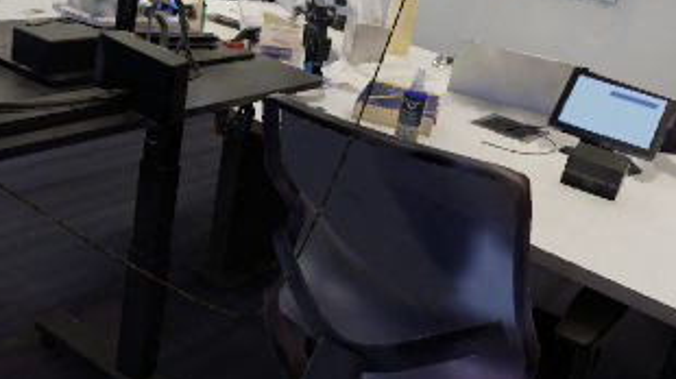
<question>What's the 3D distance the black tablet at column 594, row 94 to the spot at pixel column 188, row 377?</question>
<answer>1.24m</answer>
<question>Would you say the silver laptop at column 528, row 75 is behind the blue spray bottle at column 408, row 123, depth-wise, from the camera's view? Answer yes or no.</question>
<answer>Yes</answer>
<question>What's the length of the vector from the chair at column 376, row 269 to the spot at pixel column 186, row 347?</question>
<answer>1.02m</answer>
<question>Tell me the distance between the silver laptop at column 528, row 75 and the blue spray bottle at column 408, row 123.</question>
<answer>0.60m</answer>
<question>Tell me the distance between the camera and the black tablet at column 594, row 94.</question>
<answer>1.70m</answer>
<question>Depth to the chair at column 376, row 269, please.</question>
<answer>1.17m</answer>
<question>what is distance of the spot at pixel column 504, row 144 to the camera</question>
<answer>1.68m</answer>
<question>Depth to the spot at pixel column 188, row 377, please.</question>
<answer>1.91m</answer>
